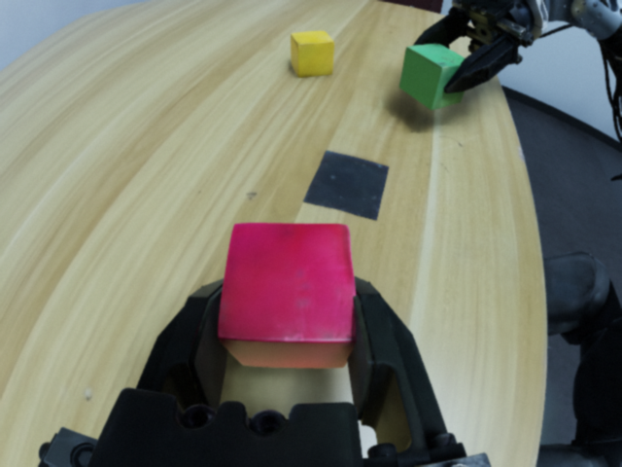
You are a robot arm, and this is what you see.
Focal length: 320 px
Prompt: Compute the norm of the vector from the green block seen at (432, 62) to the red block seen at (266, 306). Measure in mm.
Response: 206 mm

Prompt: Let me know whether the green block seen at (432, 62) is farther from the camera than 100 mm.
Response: Yep

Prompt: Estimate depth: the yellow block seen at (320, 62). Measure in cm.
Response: 29.2 cm

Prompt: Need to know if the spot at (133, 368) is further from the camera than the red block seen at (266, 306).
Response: Yep

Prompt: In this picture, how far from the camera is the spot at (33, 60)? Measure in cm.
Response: 47.5 cm

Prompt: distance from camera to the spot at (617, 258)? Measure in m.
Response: 1.062 m

